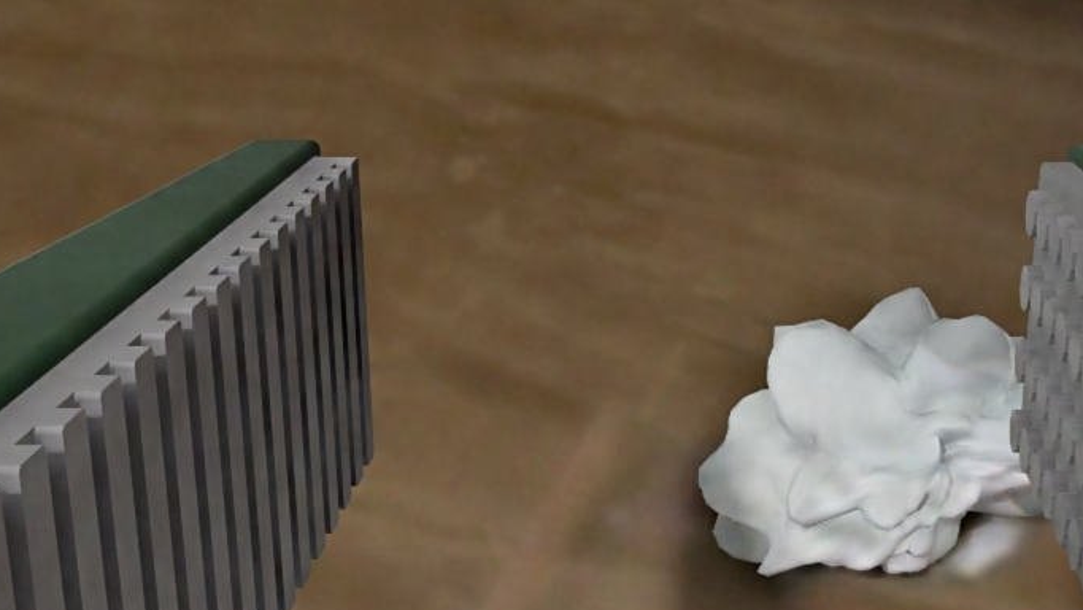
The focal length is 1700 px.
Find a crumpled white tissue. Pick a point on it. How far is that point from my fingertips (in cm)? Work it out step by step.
Where the fingertips would meet: at (689, 311), depth ≈ 12.0 cm
Crumpled white tissue: at (828, 423), depth ≈ 22.5 cm
Forward = object depth − fingertip depth = 22.5 − 12.0 = 10.5 cm
Right of the fingertips ≈ 2.1 cm
Down from the fingertips ≈ 0.7 cm
Total distance = √(forward² + right² + down²) = √(10.5² + 2.1² + 0.7²) = 10.7 cm
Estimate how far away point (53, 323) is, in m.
0.073
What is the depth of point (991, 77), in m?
0.265
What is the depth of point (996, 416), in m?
0.222
